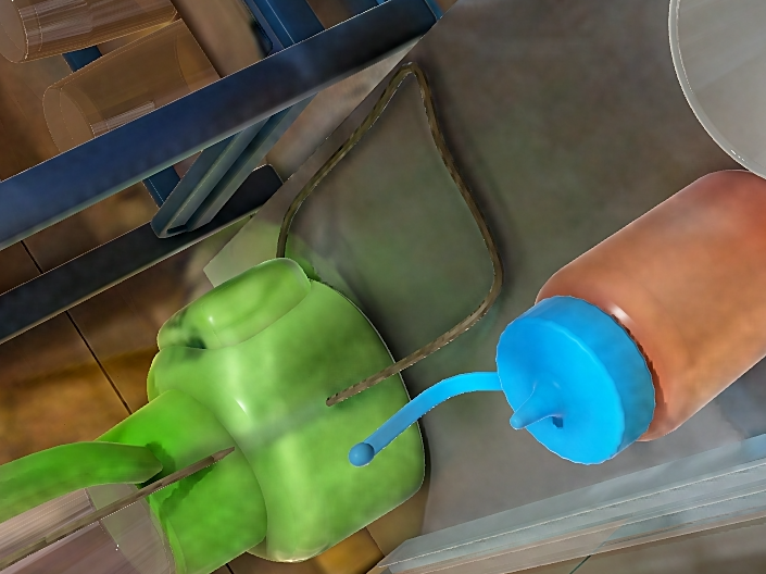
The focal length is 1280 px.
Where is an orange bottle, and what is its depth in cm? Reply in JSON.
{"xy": [745, 251], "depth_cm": 46.7}
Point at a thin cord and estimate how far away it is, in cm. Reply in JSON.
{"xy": [390, 86], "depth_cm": 63.7}
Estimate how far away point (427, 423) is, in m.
0.769
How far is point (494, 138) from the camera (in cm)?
60.6
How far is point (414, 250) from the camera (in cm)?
69.6
